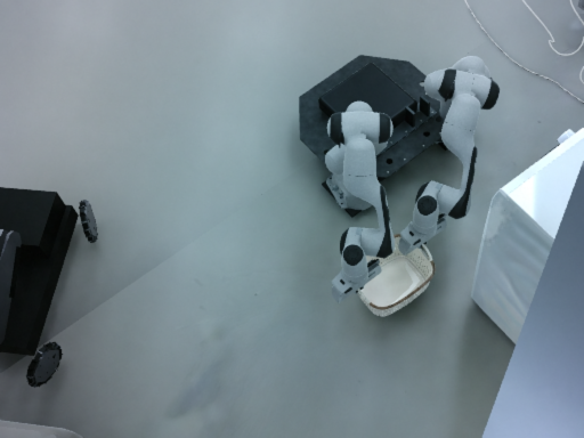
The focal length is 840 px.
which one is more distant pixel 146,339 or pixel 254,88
I'd go with pixel 254,88.
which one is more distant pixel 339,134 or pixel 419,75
I'd go with pixel 419,75.
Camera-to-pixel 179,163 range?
The camera is 3.66 m from pixel 179,163.
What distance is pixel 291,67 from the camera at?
Roughly 3.86 m.
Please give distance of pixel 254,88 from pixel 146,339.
Roughly 1.26 m.
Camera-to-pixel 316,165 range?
Pixel 316,165 sits about 3.58 m away.
